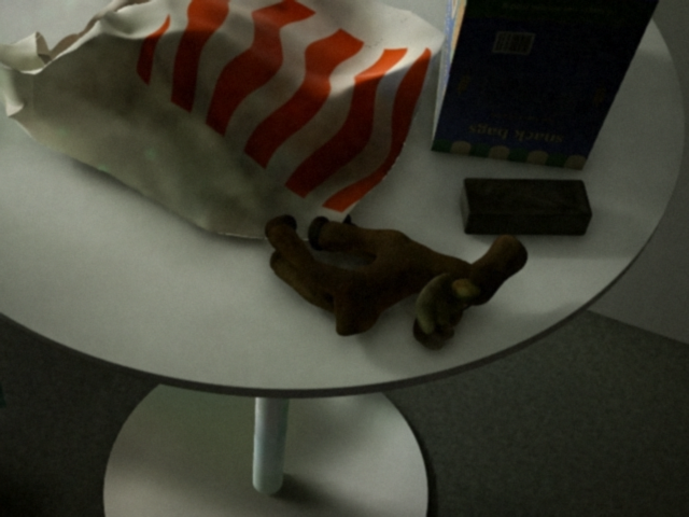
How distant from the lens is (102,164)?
1.065m

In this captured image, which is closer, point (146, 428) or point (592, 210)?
point (592, 210)

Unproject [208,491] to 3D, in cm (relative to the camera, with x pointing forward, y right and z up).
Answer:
(201.4, -25.6, -43.7)

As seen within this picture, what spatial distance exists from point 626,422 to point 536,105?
1.303 m

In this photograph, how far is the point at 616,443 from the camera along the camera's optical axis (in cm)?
217.6

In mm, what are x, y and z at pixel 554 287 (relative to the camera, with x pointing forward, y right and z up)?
(1035, 203, -27)

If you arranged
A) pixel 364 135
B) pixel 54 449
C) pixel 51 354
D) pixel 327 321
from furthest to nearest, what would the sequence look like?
1. pixel 51 354
2. pixel 54 449
3. pixel 364 135
4. pixel 327 321

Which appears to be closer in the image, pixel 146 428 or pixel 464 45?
pixel 464 45

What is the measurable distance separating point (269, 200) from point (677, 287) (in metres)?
1.427

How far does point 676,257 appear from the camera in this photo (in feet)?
7.132

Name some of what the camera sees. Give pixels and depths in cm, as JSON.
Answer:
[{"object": "brown plush toy", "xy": [352, 293], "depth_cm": 95.0}, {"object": "small dark rectangular block", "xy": [566, 211], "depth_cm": 105.6}]

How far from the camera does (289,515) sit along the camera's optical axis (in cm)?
199.7

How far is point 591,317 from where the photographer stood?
2.376 m

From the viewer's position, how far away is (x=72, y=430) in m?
2.091

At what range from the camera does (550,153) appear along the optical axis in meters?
1.122

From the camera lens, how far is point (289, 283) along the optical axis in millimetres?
991

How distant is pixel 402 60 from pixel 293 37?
117mm

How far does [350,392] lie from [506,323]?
0.541ft
